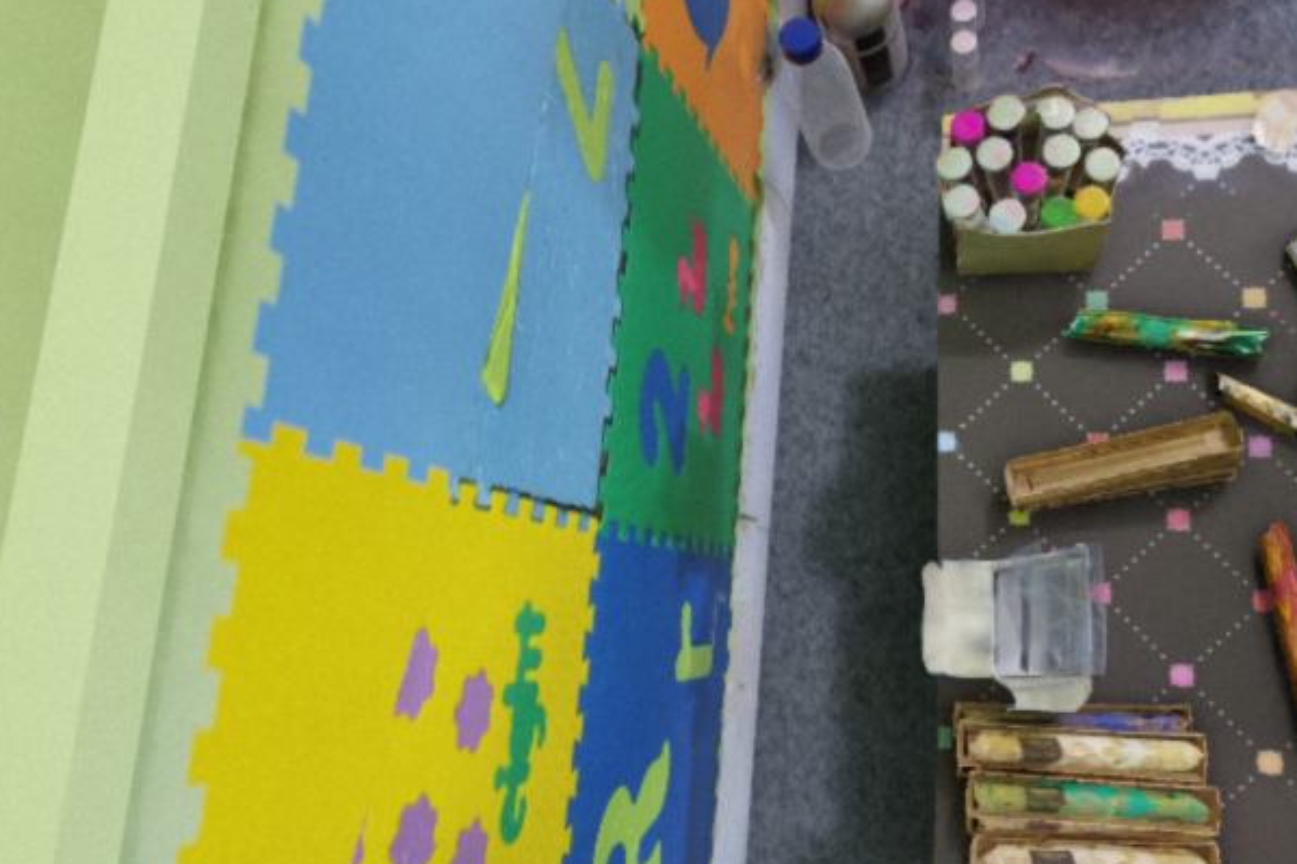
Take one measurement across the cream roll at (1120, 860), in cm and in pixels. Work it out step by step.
Actual size: about 13.2 cm
Edge pixels: (976, 858), (1205, 862)
Size in the image = sqrt((1205 - 976)^2 + (862 - 858)^2) = 229 px
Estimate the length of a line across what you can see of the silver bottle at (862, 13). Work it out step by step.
Actual size: about 7.0 cm
Edge pixels: (818, 22), (898, 7)
Size in the image = sqrt((898 - 818)^2 + (22 - 7)^2) = 81 px
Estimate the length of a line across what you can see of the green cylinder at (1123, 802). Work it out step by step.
Actual size: about 13.1 cm
Edge pixels: (974, 792), (1208, 808)
Size in the image = sqrt((1208 - 974)^2 + (808 - 792)^2) = 235 px
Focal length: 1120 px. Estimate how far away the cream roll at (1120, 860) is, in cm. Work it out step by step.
Distance = focal length * actual size / size in the image = 1120 * 13.2 / 229 = 64.6 cm
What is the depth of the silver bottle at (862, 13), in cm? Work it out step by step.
Distance = focal length * actual size / size in the image = 1120 * 7.0 / 81 = 96.8 cm
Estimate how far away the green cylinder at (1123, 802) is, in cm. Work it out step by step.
Distance = focal length * actual size / size in the image = 1120 * 13.1 / 235 = 62.4 cm
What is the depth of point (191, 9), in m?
0.32
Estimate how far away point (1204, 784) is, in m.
0.67
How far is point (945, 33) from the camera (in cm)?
108.5
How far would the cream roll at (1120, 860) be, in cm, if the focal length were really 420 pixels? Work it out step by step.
Distance = focal length * actual size / size in the image = 420 * 13.2 / 229 = 24.2 cm
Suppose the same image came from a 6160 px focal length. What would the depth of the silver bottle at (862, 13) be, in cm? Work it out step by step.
Distance = focal length * actual size / size in the image = 6160 * 7.0 / 81 = 532.3 cm
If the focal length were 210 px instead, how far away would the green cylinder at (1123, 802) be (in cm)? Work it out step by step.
Distance = focal length * actual size / size in the image = 210 * 13.1 / 235 = 11.7 cm
